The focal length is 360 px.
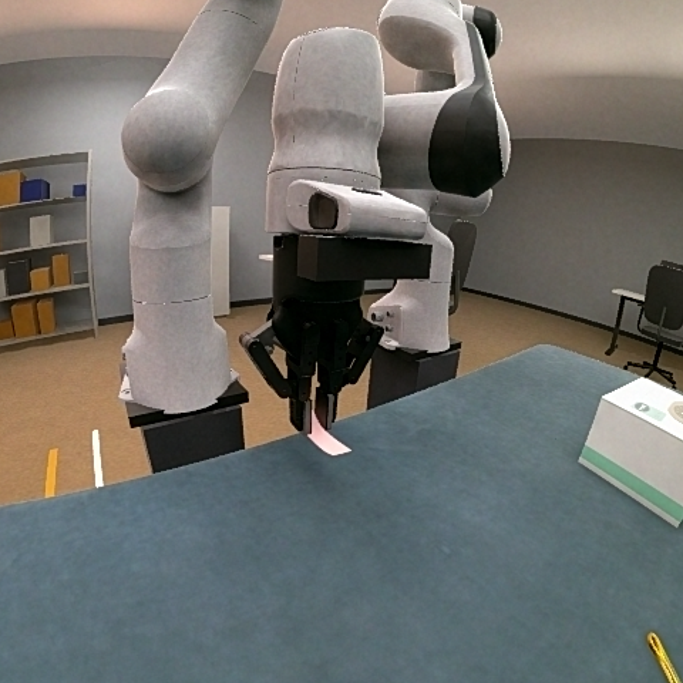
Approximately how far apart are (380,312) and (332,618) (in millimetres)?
630

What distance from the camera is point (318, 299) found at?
0.830ft

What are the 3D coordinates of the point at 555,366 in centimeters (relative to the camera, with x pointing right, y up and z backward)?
(47.6, -5.3, -69.3)

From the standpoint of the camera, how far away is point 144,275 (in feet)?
1.232

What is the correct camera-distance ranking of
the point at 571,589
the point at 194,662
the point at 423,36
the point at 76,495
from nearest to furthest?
the point at 194,662
the point at 571,589
the point at 76,495
the point at 423,36

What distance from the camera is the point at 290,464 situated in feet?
1.173

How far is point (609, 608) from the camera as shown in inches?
6.52

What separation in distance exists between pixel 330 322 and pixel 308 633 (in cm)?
23.5

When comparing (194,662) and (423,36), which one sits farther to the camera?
(423,36)

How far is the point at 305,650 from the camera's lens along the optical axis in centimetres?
16.3

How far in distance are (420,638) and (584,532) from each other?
0.643 ft

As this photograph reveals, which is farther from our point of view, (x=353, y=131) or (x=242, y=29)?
(x=242, y=29)

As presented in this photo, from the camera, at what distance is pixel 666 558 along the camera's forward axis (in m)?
0.192

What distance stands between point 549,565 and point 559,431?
0.257m

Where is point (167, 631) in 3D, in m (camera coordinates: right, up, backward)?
(-0.114, -0.190, -0.159)

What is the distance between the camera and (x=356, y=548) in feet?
0.833

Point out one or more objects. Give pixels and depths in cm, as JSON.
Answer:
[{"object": "product box", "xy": [663, 457], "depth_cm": 25.4}]

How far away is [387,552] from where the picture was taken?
0.250 meters
